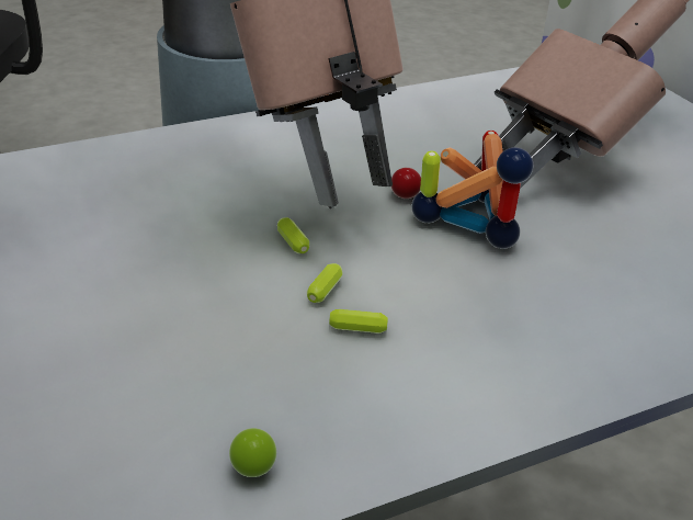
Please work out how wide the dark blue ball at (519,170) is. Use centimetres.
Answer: about 3.4 centimeters
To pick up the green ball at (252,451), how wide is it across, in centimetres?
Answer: about 3.3 centimeters
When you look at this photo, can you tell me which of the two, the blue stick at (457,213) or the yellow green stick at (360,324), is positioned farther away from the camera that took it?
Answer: the blue stick
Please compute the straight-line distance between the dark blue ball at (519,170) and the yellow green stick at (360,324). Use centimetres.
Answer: about 20.6 centimeters
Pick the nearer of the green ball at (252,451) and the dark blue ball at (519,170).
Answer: the green ball
